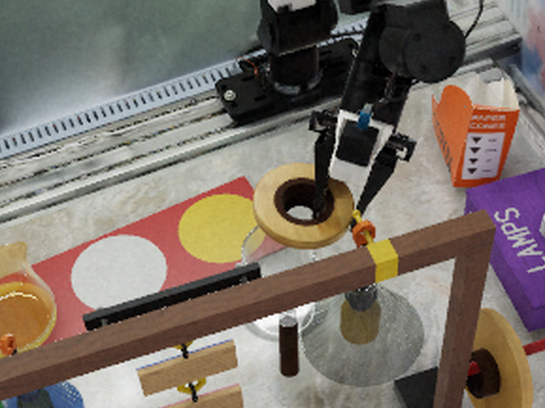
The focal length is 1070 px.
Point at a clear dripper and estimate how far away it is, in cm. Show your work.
Pixel: (357, 340)
Opposite edges: (305, 356), (422, 319)
Size in pixels = √((422 - 305)² + (356 - 319)²) = 123 px
Actual size ≈ 11.0 cm
Depth = focal length · actual size / size in pixels = 1070 · 11.0 / 123 = 95.7 cm
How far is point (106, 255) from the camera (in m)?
1.263
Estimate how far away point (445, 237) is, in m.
0.817
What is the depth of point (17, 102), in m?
1.427
